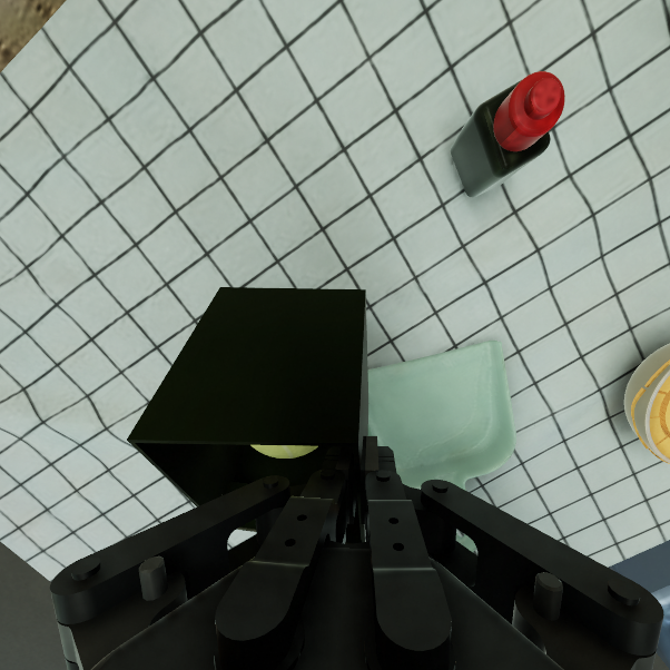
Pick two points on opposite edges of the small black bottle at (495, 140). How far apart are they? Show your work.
Real size ≈ 4.5 cm
Edges: (476, 108), (515, 173)
Size in pixels = sqrt((515 - 476)^2 + (173 - 108)^2) = 76 px
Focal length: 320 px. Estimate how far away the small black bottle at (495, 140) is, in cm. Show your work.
Depth = focal length * real size / size in pixels = 320 * 4.5 / 76 = 18.9 cm
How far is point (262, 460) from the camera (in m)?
0.22
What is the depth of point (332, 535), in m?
0.09
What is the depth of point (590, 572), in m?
0.07
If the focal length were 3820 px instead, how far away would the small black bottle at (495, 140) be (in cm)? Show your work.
Depth = focal length * real size / size in pixels = 3820 * 4.5 / 76 = 226.2 cm
